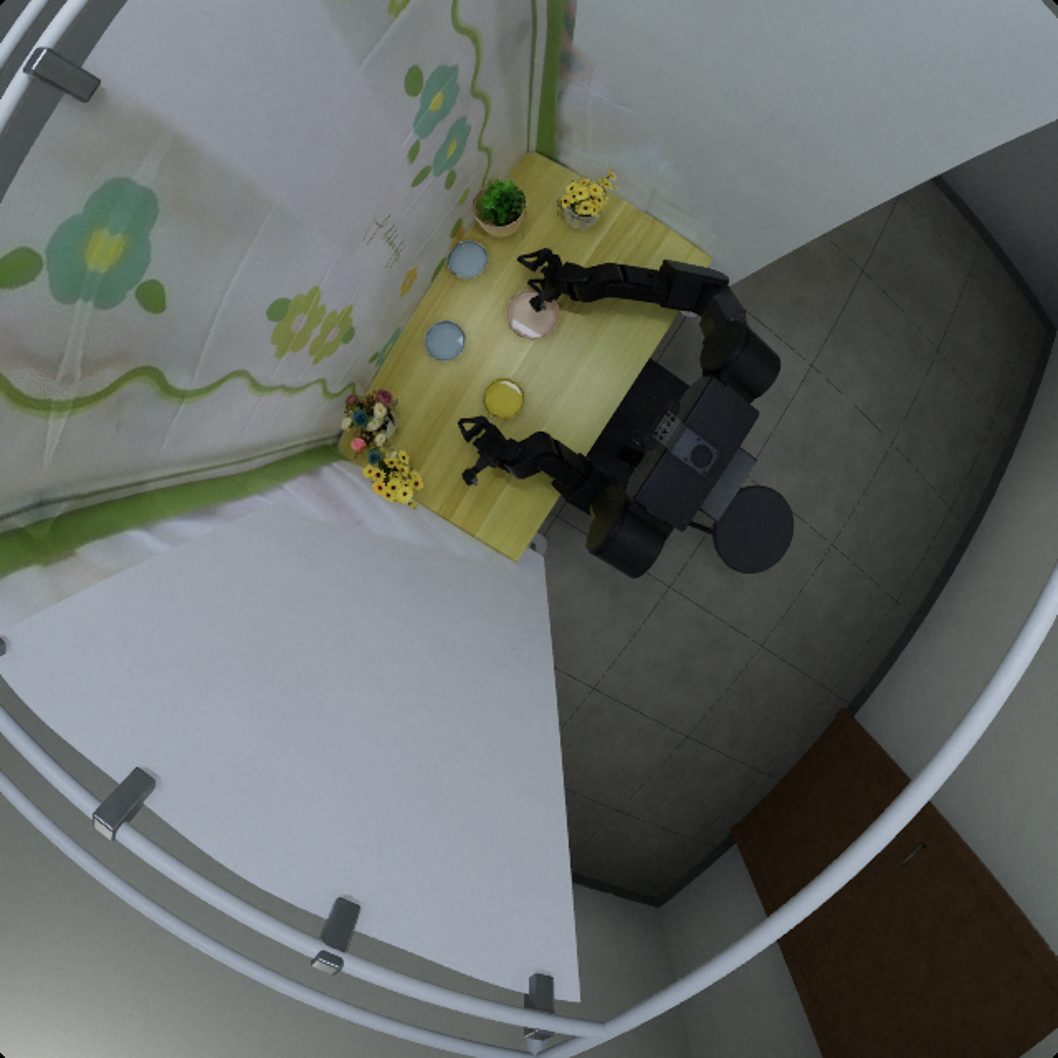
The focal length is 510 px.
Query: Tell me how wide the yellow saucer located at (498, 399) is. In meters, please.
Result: Somewhere near 0.11 meters.
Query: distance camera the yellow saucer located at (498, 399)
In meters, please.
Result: Approximately 1.31 meters.
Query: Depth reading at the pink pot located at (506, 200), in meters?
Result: 1.08 meters or so.
